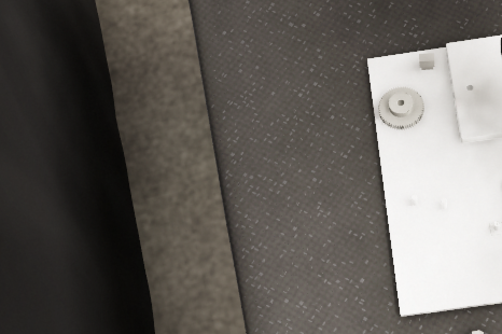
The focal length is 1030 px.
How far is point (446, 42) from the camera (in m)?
1.452
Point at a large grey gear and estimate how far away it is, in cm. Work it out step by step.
Pixel: (404, 102)
Endpoints: (378, 108), (424, 108)
Span in the image = 424 - 378 = 46 px
Actual span ~ 6.3 cm
Depth = focal length * actual span / span in the image = 1030 * 6.3 / 46 = 141.1 cm
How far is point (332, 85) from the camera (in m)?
1.447
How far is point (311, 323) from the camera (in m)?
1.332
